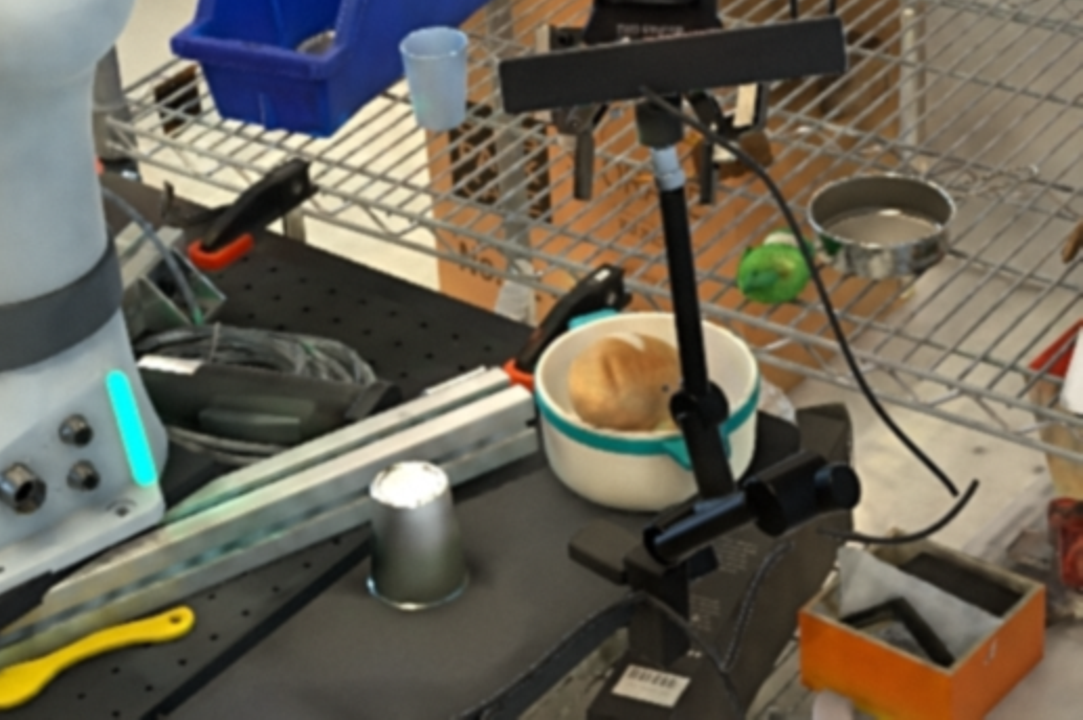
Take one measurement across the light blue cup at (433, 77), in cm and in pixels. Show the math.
Physical size ≈ 7.8 cm
Edge pixels: (433, 27), (433, 131)
Size in the image = 131 - 27 = 104 px
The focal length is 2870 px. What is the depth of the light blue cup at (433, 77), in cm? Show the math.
Depth = focal length × physical size / size in the image = 2870 × 7.8 / 104 = 215.2 cm
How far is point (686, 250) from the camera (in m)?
1.52
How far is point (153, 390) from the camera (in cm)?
172.4
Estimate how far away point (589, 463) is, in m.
1.62
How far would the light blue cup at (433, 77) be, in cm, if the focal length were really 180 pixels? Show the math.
Depth = focal length × physical size / size in the image = 180 × 7.8 / 104 = 13.5 cm
